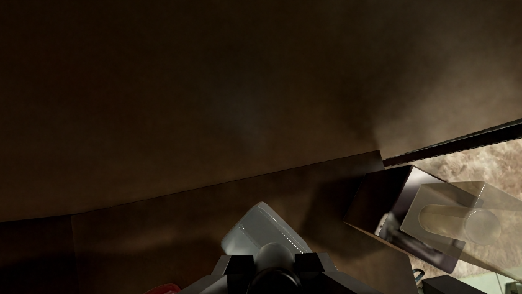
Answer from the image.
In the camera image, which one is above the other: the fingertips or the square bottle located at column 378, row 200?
In the camera image, the square bottle located at column 378, row 200 is above the fingertips.
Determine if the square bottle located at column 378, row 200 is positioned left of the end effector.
no
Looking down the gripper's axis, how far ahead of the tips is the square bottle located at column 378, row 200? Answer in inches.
2.1 in from the fingertips.
